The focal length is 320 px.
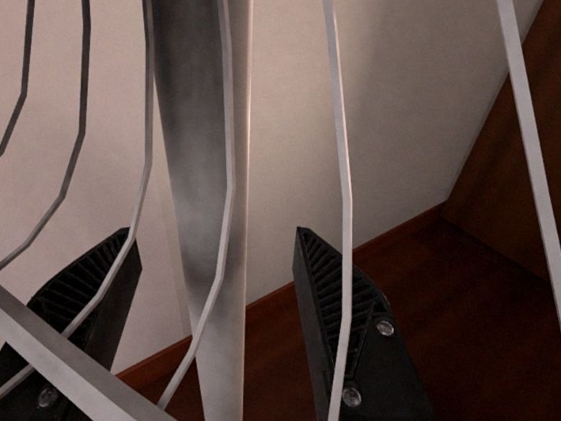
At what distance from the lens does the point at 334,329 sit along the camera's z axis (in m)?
0.108

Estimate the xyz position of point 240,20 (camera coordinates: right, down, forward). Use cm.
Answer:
(-1.1, -5.2, 8.3)

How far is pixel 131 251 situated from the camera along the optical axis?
0.129 m

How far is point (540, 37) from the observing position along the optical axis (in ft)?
3.125

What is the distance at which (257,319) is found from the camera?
102.9 cm

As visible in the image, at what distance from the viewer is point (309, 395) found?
0.910 meters

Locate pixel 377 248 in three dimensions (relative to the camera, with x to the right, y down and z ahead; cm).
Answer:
(34.4, 12.9, 127.2)

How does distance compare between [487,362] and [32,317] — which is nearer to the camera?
[32,317]

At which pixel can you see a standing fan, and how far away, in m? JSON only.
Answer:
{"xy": [204, 132], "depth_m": 0.097}

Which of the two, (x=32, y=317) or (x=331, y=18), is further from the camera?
(x=32, y=317)

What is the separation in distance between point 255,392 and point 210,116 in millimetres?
945

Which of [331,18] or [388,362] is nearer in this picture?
[331,18]

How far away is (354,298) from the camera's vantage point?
11.6cm

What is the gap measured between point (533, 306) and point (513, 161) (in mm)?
481

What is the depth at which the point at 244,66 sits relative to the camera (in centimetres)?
9.3

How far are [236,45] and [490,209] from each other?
1.374 metres

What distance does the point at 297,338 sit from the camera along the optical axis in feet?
3.354

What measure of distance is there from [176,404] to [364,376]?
921mm
